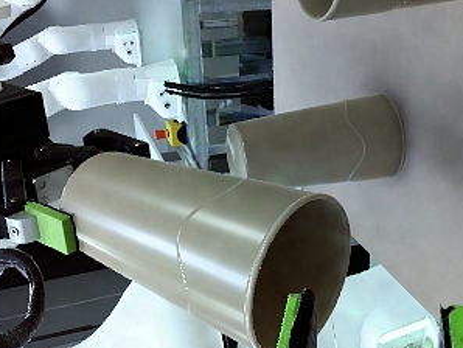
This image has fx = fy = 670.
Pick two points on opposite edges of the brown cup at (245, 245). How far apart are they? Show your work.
True span ≈ 17.2 cm
Endpoints: (90, 156), (337, 299)
Span in pixels = √((337 − 90)² + (299 − 156)²) = 285 px
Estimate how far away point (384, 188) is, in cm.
71.2
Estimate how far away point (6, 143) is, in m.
0.46
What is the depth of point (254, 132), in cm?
61.0
